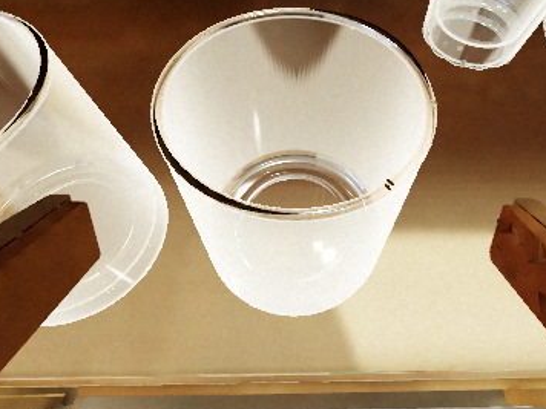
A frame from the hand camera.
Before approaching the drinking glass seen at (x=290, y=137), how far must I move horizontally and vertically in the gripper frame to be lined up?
left: 0.4 cm, down: 1.2 cm
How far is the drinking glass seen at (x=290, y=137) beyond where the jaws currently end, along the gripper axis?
~9.9 cm
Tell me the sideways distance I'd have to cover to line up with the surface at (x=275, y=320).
left: 1.0 cm
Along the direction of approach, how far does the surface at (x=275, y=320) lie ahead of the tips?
~5.2 cm
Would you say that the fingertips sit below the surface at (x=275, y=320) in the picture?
no
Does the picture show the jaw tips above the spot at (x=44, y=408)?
yes
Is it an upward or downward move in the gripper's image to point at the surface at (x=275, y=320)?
down
